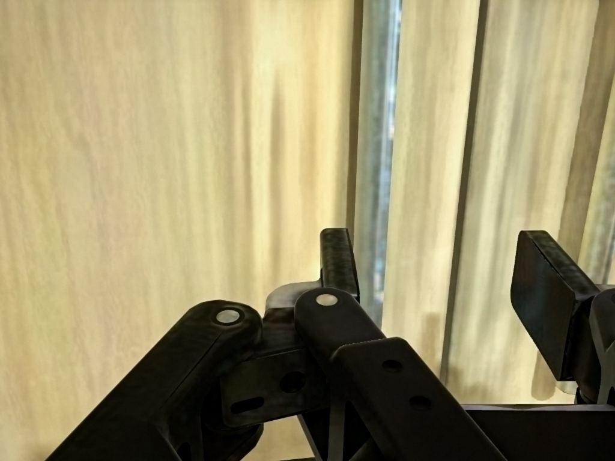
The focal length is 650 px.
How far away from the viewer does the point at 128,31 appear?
22.0 cm

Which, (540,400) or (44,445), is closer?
(44,445)

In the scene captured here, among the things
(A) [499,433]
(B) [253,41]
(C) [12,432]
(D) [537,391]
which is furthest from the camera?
(D) [537,391]

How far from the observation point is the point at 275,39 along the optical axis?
0.229 m

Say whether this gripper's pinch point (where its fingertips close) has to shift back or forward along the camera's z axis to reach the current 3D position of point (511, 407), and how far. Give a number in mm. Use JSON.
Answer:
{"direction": "back", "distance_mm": 69}

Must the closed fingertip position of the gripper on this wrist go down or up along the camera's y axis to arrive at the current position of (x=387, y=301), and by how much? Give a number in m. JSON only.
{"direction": "down", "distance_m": 0.023}

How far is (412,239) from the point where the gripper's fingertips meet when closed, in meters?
0.098

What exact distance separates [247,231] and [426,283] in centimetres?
8.0

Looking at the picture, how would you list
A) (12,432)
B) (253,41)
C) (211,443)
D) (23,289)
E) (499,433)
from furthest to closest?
1. (12,432)
2. (23,289)
3. (253,41)
4. (211,443)
5. (499,433)

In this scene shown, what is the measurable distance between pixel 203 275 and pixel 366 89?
0.101 meters

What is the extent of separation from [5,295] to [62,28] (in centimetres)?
10.4

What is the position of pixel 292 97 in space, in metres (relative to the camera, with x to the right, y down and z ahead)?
(-0.005, -0.048, 0.238)

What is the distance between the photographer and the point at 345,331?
11.2cm

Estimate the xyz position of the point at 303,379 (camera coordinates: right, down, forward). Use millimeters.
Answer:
(-1, 28, 122)

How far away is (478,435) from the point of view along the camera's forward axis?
8.2 centimetres

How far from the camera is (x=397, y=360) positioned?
0.317 feet

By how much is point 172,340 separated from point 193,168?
140 millimetres

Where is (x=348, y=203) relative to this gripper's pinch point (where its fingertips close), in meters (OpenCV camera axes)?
(-0.016, -0.018, 0.087)

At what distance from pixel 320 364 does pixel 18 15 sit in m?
0.169

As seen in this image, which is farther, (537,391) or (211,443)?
(537,391)

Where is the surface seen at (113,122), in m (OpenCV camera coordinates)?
(-0.069, -0.038, 0.231)

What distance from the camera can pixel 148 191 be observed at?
0.243 metres

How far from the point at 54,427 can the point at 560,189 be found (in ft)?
0.770

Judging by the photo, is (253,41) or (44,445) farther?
(44,445)

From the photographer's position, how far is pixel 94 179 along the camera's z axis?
23.8 centimetres

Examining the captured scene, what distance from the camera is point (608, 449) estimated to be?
8.9 centimetres

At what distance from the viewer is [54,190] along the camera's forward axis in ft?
0.780
